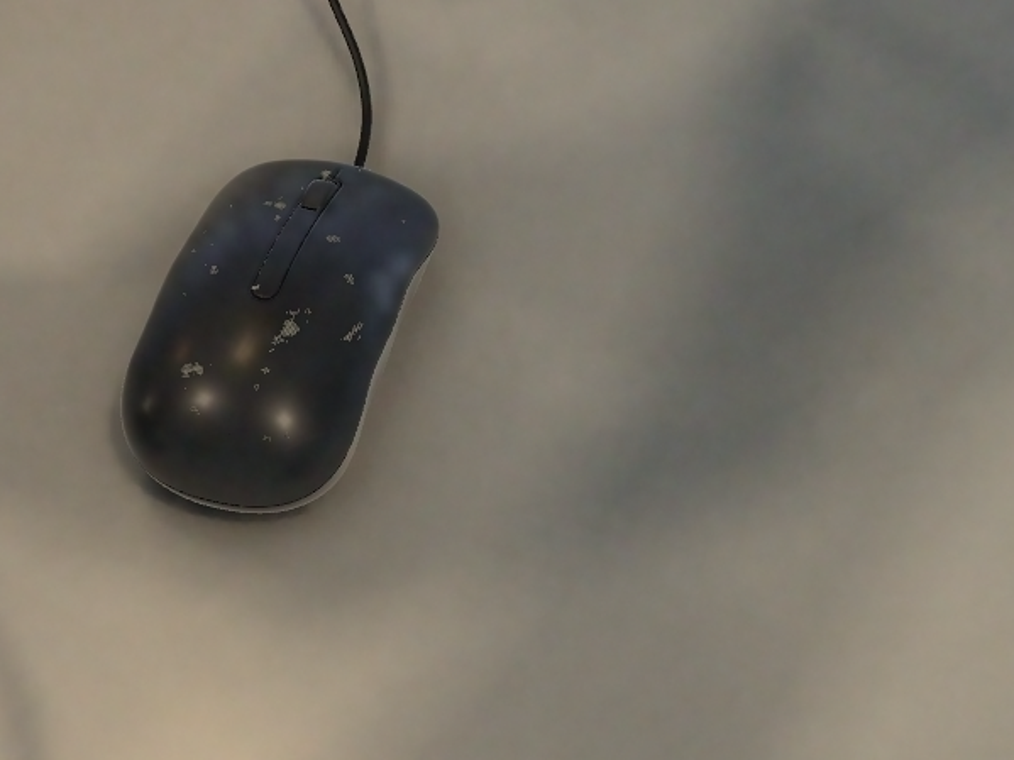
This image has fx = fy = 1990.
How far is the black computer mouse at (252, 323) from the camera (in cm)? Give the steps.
Actual size ~ 6.2 cm
Edge pixels: (159, 287), (382, 374)
Apparent size = sqrt((382 - 159)**2 + (374 - 287)**2) = 239 px
Depth = focal length * actual size / apparent size = 1990 * 6.2 / 239 = 51.6 cm
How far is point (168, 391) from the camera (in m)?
0.50
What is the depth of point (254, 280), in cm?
51.1
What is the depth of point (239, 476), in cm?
49.5
